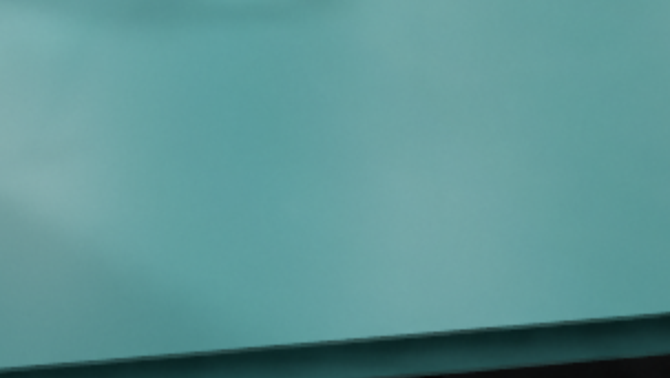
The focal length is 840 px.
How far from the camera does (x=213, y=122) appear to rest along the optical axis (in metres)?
0.260

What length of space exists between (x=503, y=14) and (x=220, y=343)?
0.187 m

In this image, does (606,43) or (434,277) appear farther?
(606,43)

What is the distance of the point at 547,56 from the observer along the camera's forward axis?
11.86 inches

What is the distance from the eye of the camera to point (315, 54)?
294 mm

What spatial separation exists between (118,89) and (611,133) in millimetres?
159

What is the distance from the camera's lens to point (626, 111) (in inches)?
10.95

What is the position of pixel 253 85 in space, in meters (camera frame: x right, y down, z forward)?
(-0.028, -0.035, 0.277)

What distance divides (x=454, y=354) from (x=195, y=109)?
11.0 centimetres

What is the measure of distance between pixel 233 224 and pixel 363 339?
5.0cm

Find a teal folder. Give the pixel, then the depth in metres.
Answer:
(427, 71), 0.289 metres

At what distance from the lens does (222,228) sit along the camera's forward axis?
0.225 meters

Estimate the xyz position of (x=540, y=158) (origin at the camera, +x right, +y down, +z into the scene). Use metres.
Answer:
(0.062, -0.010, 0.257)

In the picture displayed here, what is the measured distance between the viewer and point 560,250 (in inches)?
8.96

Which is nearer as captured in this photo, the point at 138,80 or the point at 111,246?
the point at 111,246

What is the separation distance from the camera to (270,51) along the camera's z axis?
29.3 cm

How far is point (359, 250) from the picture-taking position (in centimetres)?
22.3

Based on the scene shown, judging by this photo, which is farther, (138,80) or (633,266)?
(138,80)
